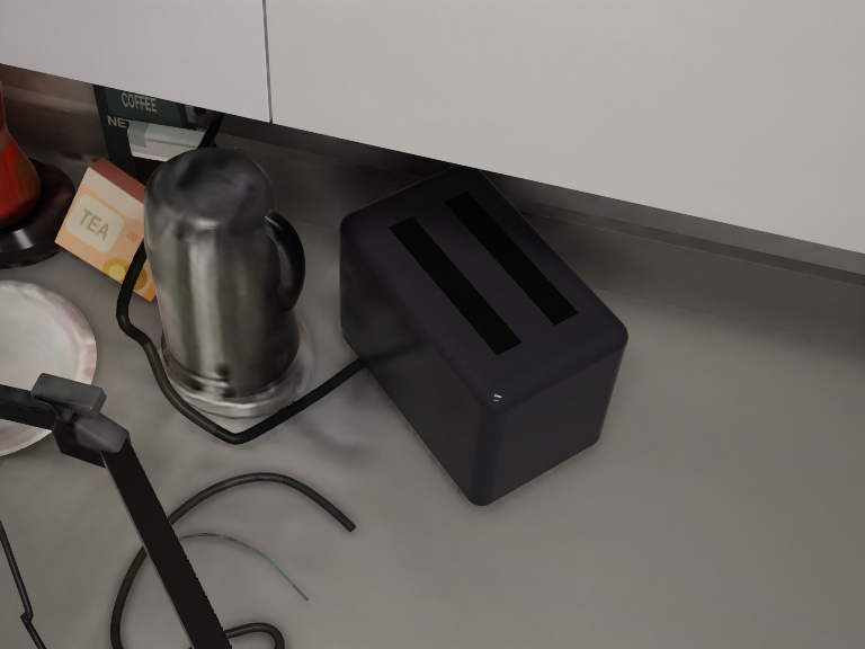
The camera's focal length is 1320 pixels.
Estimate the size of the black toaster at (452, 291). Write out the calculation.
True size ≈ 32.0 cm
Endpoints: (380, 198), (578, 453)
Size in the image = √((578 − 380)² + (453 − 198)²) = 323 px
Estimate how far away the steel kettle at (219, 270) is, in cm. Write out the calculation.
True size ≈ 14.9 cm
Endpoints: (154, 285), (304, 252)
Size in the image = √((304 − 154)² + (285 − 252)²) = 154 px
Depth = focal length × true size / size in the image = 1320 × 14.9 / 154 = 127.7 cm
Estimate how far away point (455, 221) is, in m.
1.283
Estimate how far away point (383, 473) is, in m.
1.332
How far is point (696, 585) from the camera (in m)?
1.275
